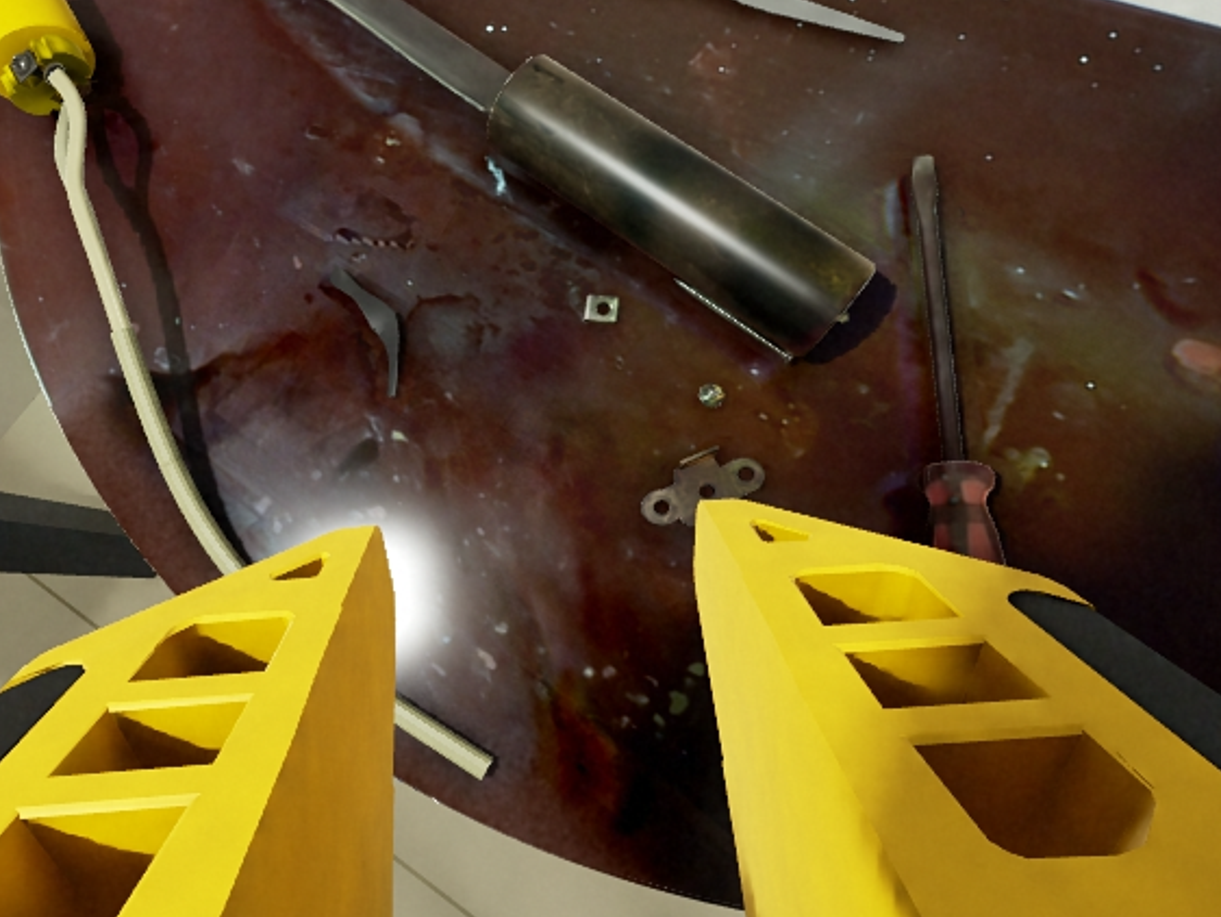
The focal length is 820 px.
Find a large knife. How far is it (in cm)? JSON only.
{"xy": [822, 274], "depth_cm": 19.9}
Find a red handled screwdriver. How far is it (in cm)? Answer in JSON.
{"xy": [946, 494], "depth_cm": 20.0}
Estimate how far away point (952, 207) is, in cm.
23.2
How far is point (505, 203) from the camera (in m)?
0.24
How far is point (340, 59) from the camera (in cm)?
26.1
